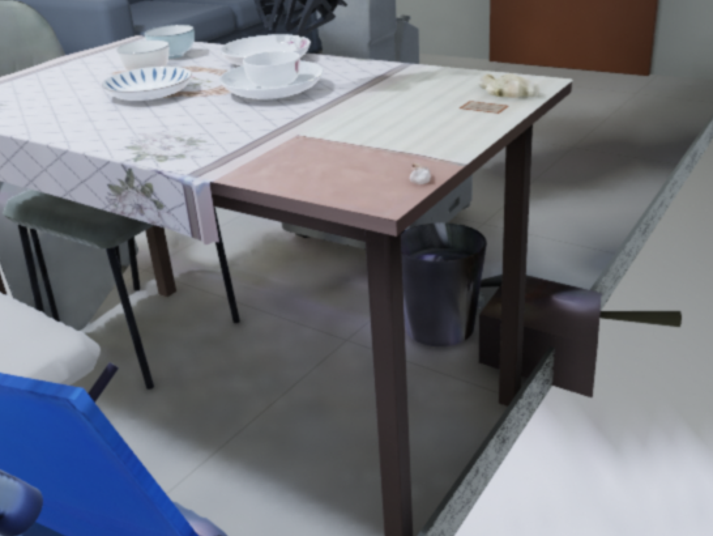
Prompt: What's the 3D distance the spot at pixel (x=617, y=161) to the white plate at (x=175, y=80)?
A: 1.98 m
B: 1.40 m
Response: A

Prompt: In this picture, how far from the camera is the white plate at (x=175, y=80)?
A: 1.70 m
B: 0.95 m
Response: A

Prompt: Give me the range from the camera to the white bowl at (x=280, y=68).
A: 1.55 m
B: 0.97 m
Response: A

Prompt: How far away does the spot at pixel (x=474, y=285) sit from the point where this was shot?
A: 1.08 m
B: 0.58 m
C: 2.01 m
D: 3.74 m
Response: C

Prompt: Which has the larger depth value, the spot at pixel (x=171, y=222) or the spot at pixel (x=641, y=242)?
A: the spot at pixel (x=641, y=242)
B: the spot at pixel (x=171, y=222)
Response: A

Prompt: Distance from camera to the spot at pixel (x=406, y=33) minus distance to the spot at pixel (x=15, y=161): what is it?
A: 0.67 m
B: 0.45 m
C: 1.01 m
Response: C

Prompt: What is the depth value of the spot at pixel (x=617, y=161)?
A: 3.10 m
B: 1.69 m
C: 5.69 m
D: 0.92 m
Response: A

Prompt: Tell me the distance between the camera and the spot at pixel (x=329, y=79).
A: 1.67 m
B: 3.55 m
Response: A

